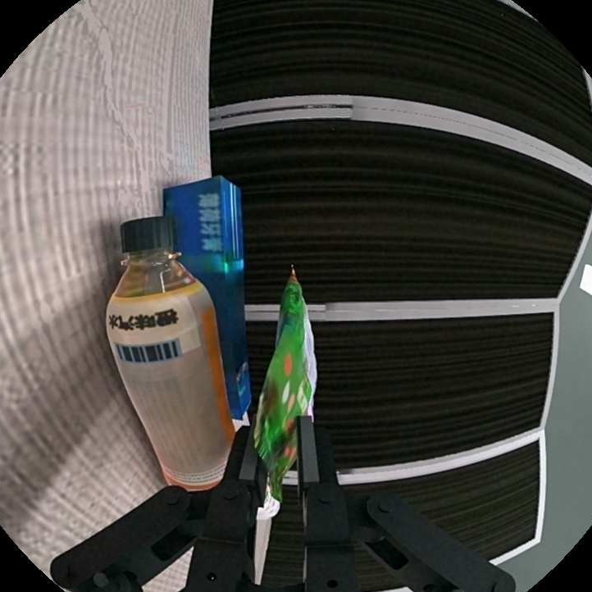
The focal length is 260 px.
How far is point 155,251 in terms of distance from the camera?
0.356ft

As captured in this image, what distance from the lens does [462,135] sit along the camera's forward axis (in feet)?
1.235

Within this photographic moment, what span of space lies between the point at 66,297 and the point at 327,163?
487mm

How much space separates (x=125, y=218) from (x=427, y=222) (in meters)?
0.564

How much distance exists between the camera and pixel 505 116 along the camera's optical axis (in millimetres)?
330

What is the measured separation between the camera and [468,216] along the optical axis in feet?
1.581

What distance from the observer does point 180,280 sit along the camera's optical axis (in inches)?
4.50

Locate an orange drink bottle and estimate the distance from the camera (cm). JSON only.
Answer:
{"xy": [145, 306], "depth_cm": 9.8}

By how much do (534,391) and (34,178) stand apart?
116.7 centimetres

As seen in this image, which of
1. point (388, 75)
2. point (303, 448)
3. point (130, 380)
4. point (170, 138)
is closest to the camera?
point (303, 448)

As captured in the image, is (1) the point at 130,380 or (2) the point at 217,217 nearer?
(1) the point at 130,380

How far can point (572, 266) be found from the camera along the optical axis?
1.592 ft

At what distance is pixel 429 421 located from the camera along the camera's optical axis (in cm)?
62.4

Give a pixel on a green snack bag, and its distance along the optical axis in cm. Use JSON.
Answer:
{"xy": [291, 357], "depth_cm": 9.0}

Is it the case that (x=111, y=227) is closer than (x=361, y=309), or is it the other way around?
(x=111, y=227)

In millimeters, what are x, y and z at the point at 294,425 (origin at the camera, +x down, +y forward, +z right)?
(54, 98, -1)

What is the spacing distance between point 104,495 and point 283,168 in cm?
54.2

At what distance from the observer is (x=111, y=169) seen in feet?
0.360

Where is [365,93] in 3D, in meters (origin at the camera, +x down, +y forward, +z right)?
(-0.388, 0.368, 0.132)
